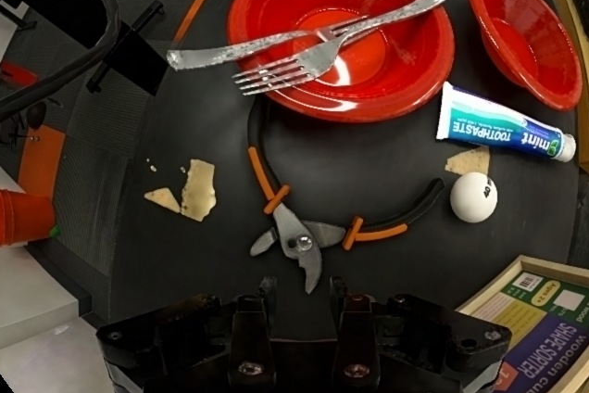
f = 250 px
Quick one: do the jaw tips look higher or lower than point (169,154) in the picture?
lower
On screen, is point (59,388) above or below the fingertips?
below
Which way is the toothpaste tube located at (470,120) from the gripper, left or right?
right
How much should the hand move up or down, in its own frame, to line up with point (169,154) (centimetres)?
up 9.4cm
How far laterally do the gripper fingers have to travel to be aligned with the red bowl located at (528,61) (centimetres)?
right 27.2cm
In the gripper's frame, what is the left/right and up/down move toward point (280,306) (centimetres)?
left 1.9cm / down 3.1cm
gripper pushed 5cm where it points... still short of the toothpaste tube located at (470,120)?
no
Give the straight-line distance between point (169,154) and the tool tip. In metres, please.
0.158m
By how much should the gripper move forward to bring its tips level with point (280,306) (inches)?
1.6in
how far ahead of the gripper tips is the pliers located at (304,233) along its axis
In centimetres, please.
3.0cm
